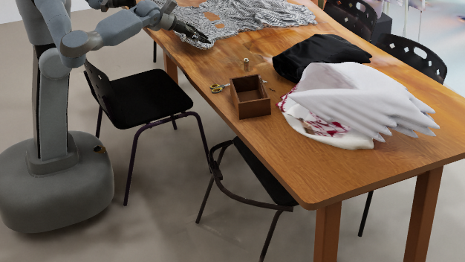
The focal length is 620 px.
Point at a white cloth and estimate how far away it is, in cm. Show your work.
Pixel: (310, 109)
Opposite edges: (291, 88), (431, 130)
Apparent size = sqrt((431 - 291)^2 + (130 - 88)^2) = 146 px
Actual size: about 56.7 cm
Distance from the camera = focal length * actual size / apparent size = 620 * 56.7 / 146 = 240.8 cm
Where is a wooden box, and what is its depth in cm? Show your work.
Pixel: (252, 88)
Opposite edges: (232, 99), (268, 93)
Apparent size = sqrt((268 - 232)^2 + (99 - 93)^2) = 36 px
Actual size: about 15.7 cm
Distance from the camera = focal length * actual size / apparent size = 620 * 15.7 / 36 = 270.4 cm
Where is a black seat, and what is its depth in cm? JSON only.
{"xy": [281, 200], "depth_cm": 256.1}
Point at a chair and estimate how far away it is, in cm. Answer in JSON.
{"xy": [122, 97], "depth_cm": 322.5}
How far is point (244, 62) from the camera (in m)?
2.845
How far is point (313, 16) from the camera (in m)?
3.338
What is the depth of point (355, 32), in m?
3.575
